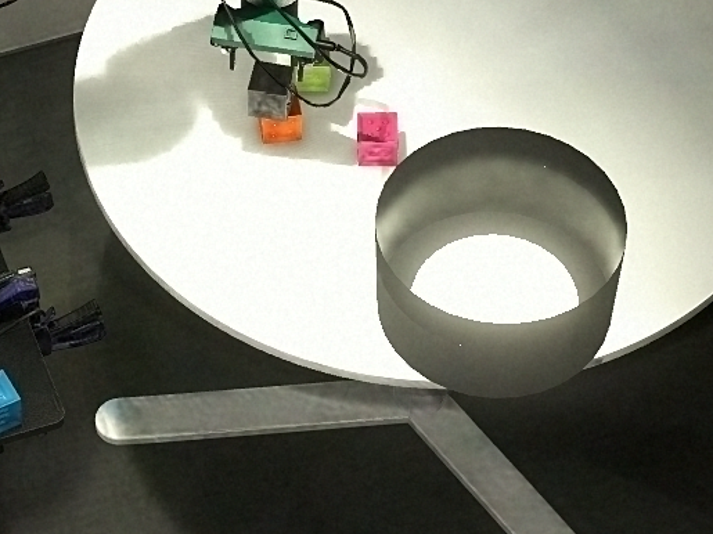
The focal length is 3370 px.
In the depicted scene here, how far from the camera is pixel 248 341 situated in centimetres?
436.0

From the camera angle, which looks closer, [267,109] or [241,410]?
[267,109]

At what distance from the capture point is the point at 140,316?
5304mm

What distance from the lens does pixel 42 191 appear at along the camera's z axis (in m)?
4.541

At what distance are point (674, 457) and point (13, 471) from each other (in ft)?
3.316

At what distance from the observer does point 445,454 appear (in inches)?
201.65

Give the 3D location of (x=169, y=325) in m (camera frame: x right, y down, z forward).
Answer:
(-0.294, 0.093, 5.294)

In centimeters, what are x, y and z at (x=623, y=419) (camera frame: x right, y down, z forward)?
(41.2, 23.6, 519.9)

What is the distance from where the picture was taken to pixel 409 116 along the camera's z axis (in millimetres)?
4589

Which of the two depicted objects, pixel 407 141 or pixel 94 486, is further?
pixel 94 486

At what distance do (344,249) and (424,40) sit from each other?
1.274 feet

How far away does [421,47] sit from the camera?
4.668 m

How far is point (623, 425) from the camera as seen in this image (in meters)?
5.193

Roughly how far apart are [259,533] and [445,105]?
2.673ft

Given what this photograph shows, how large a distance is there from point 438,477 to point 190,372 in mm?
429

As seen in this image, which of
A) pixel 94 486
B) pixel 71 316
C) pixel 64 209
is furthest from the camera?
pixel 64 209

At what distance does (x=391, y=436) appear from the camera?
5171mm
